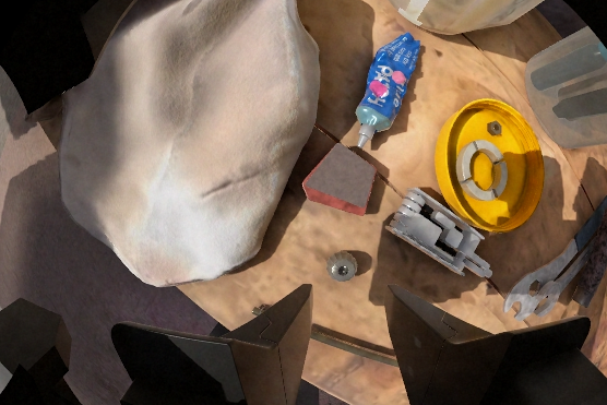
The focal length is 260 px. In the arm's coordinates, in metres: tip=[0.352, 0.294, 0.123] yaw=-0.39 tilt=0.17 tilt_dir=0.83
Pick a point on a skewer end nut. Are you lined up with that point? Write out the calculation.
Skewer end nut: at (335, 264)
Spot straight below the gripper: (340, 270)
Error right in the picture: about -0.003 m
Error up in the picture: about 0.004 m
Picture right, in the arm's axes = (cos(yaw), sin(yaw)) = (cos(-0.39), sin(-0.39)) = (0.925, -0.380)
Picture up, in the arm's axes = (-sin(yaw), cos(yaw)) = (0.380, 0.925)
Move = error right * picture right + error up * picture up = -0.003 * (0.925, -0.380) + 0.004 * (0.380, 0.925) = (-0.001, 0.005) m
Target = tip + move = (0.352, 0.294) + (-0.001, 0.005) = (0.351, 0.299) m
Length of the move = sqrt((-0.001)^2 + 0.005^2) = 0.005 m
Lined up (within 0.02 m)? 0.005 < 0.02, so yes
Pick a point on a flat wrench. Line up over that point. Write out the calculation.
Flat wrench: at (518, 288)
Spot straight below the gripper: (340, 270)
Error right in the picture: about 0.148 m
Error up in the picture: about -0.023 m
Picture right, in the arm's axes = (cos(yaw), sin(yaw)) = (cos(-0.39), sin(-0.39)) = (0.925, -0.380)
Picture up, in the arm's axes = (-sin(yaw), cos(yaw)) = (0.380, 0.925)
Move = error right * picture right + error up * picture up = 0.148 * (0.925, -0.380) + (-0.023) * (0.380, 0.925) = (0.128, -0.078) m
Target = tip + move = (0.352, 0.294) + (0.128, -0.078) = (0.480, 0.216) m
Length of the move = sqrt(0.128^2 + (-0.078)^2) = 0.150 m
Already lined up (within 0.02 m)? 0.150 >= 0.02, so no
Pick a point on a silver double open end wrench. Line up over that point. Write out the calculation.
Silver double open end wrench: at (554, 292)
Spot straight below the gripper: (340, 270)
Error right in the picture: about 0.193 m
Error up in the picture: about -0.028 m
Picture right, in the arm's axes = (cos(yaw), sin(yaw)) = (cos(-0.39), sin(-0.39)) = (0.925, -0.380)
Picture up, in the arm's axes = (-sin(yaw), cos(yaw)) = (0.380, 0.925)
Move = error right * picture right + error up * picture up = 0.193 * (0.925, -0.380) + (-0.028) * (0.380, 0.925) = (0.168, -0.099) m
Target = tip + move = (0.352, 0.294) + (0.168, -0.099) = (0.520, 0.195) m
Length of the move = sqrt(0.168^2 + (-0.099)^2) = 0.195 m
Already lined up (within 0.02 m)? 0.195 >= 0.02, so no
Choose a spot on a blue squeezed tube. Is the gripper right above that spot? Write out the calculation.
Blue squeezed tube: at (382, 85)
Spot straight below the gripper: (340, 270)
Error right in the picture: about 0.024 m
Error up in the picture: about 0.112 m
Picture right, in the arm's axes = (cos(yaw), sin(yaw)) = (cos(-0.39), sin(-0.39)) = (0.925, -0.380)
Picture up, in the arm's axes = (-sin(yaw), cos(yaw)) = (0.380, 0.925)
Move = error right * picture right + error up * picture up = 0.024 * (0.925, -0.380) + 0.112 * (0.380, 0.925) = (0.065, 0.094) m
Target = tip + move = (0.352, 0.294) + (0.065, 0.094) = (0.417, 0.388) m
Length of the move = sqrt(0.065^2 + 0.094^2) = 0.114 m
Lined up (within 0.02 m)? 0.114 >= 0.02, so no
